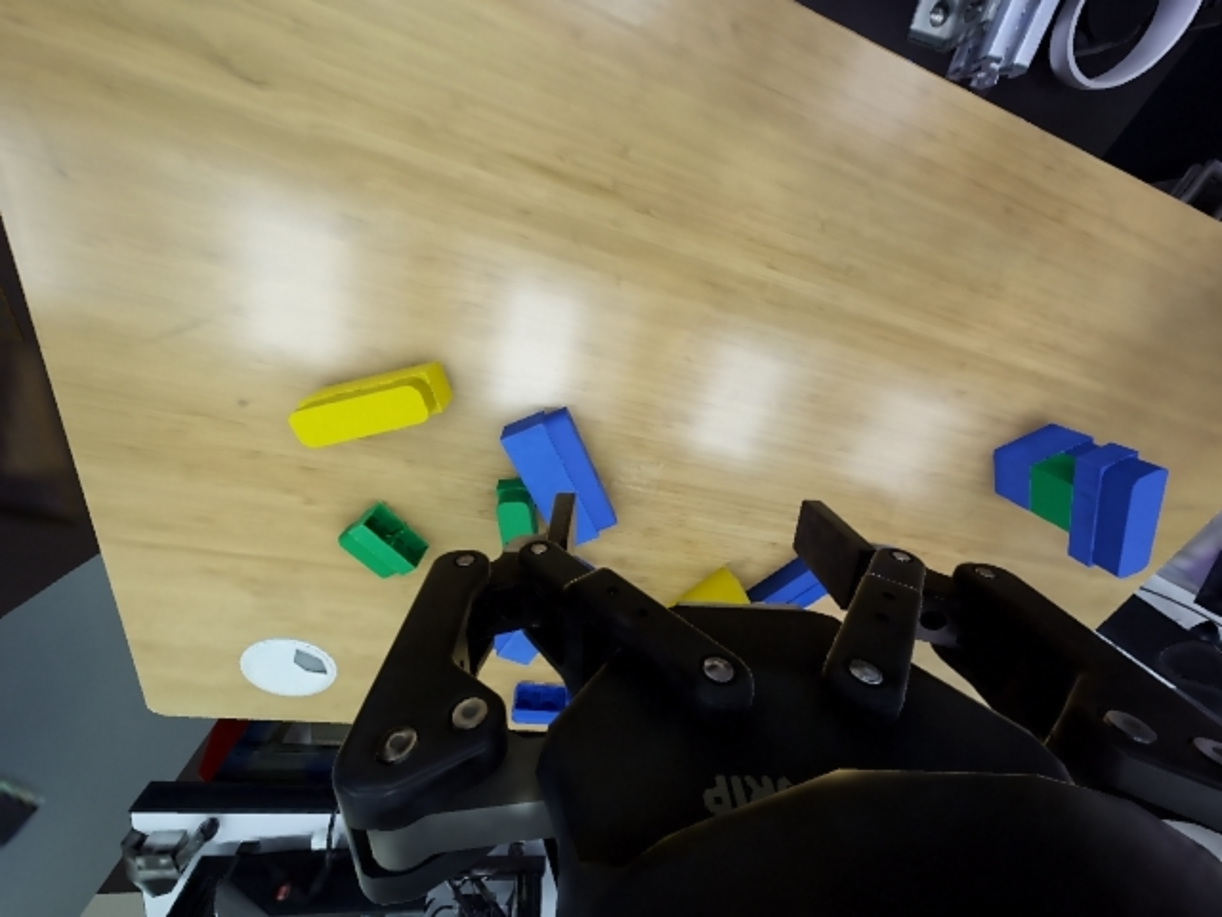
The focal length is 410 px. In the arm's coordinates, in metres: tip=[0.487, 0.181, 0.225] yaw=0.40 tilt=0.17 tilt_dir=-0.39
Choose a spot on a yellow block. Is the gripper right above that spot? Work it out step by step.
Yellow block: at (382, 409)
Going straight down, the gripper lands at: (617, 376)
Error right in the picture ≈ -0.171 m
Error up in the picture ≈ -0.007 m
Picture right, in the arm's axes = (cos(yaw), sin(yaw)) = (cos(0.40), sin(0.40)) = (0.921, 0.389)
Picture up, in the arm's axes = (-sin(yaw), cos(yaw)) = (-0.389, 0.921)
Move = error right * picture right + error up * picture up = -0.171 * (0.921, 0.389) + (-0.007) * (-0.389, 0.921) = (-0.155, -0.073) m
Target = tip + move = (0.487, 0.181) + (-0.155, -0.073) = (0.332, 0.108) m
Length of the move = sqrt((-0.155)^2 + (-0.073)^2) = 0.171 m
Lined up (within 0.02 m)? 0.171 >= 0.02, so no
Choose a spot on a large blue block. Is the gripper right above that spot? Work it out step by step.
Large blue block: at (545, 465)
Going straight down, the gripper lands at: (617, 376)
Error right in the picture ≈ -0.063 m
Error up in the picture ≈ -0.068 m
Picture right, in the arm's axes = (cos(yaw), sin(yaw)) = (cos(0.40), sin(0.40)) = (0.921, 0.389)
Picture up, in the arm's axes = (-sin(yaw), cos(yaw)) = (-0.389, 0.921)
Move = error right * picture right + error up * picture up = -0.063 * (0.921, 0.389) + (-0.068) * (-0.389, 0.921) = (-0.032, -0.087) m
Target = tip + move = (0.487, 0.181) + (-0.032, -0.087) = (0.455, 0.094) m
Length of the move = sqrt((-0.032)^2 + (-0.087)^2) = 0.093 m
Lined up (within 0.02 m)? 0.093 >= 0.02, so no
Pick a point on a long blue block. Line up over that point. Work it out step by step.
Long blue block: at (1114, 488)
Going straight down, the gripper lands at: (617, 376)
Error right in the picture ≈ 0.403 m
Error up in the picture ≈ -0.067 m
Picture right, in the arm's axes = (cos(yaw), sin(yaw)) = (cos(0.40), sin(0.40)) = (0.921, 0.389)
Picture up, in the arm's axes = (-sin(yaw), cos(yaw)) = (-0.389, 0.921)
Move = error right * picture right + error up * picture up = 0.403 * (0.921, 0.389) + (-0.067) * (-0.389, 0.921) = (0.397, 0.095) m
Target = tip + move = (0.487, 0.181) + (0.397, 0.095) = (0.884, 0.276) m
Length of the move = sqrt(0.397^2 + 0.095^2) = 0.408 m
Lined up before moving (within 0.02 m)? 0.408 >= 0.02, so no
